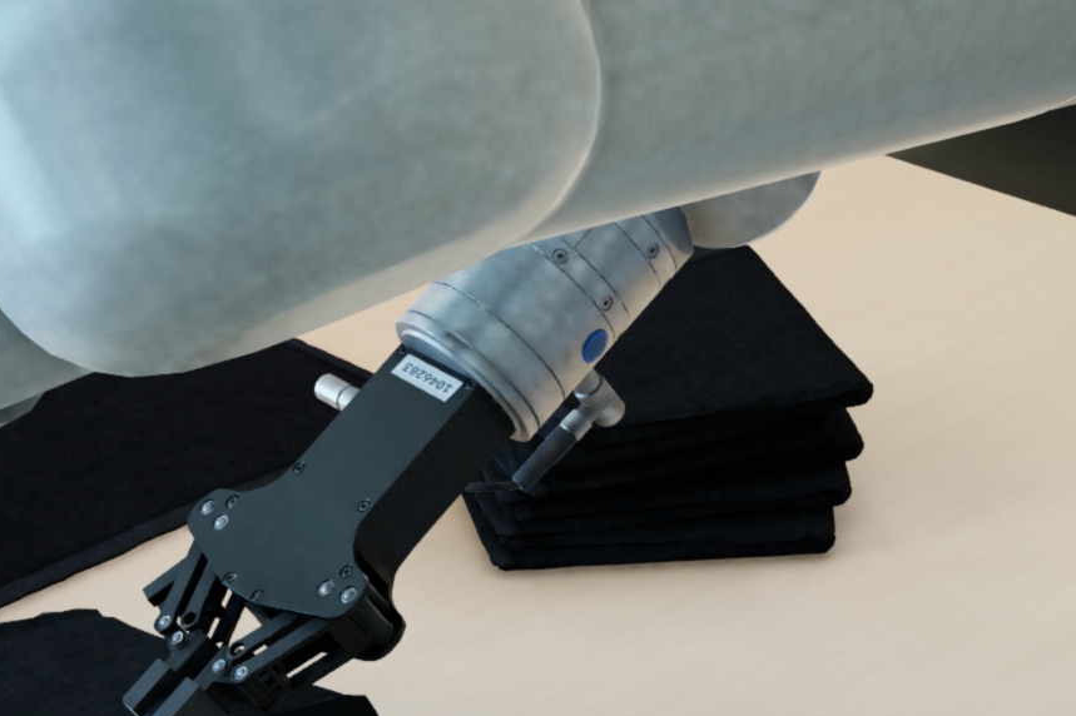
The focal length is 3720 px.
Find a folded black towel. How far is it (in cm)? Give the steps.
Pixel: (705, 493)
Edges: (486, 516), (850, 486)
Size in the image = √((850 - 486)² + (516 - 486)²) = 365 px
Real size ≈ 16.4 cm
Distance = focal length · real size / size in the image = 3720 · 16.4 / 365 = 167.1 cm
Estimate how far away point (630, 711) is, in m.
1.541
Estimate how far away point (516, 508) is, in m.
1.665
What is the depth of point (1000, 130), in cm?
243.1
